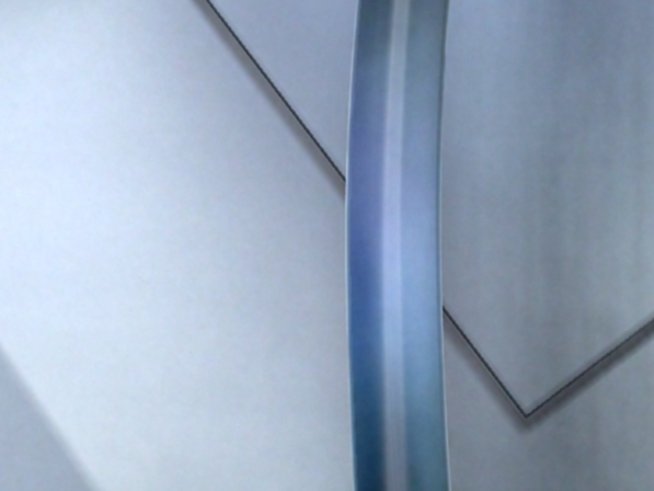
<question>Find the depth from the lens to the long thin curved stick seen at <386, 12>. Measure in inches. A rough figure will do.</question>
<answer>roughly 4 in</answer>
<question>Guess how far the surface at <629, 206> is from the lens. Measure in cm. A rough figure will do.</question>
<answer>roughly 15 cm</answer>
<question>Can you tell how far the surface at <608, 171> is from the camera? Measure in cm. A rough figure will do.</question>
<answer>roughly 15 cm</answer>
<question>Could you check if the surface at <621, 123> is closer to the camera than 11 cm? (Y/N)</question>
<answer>N</answer>
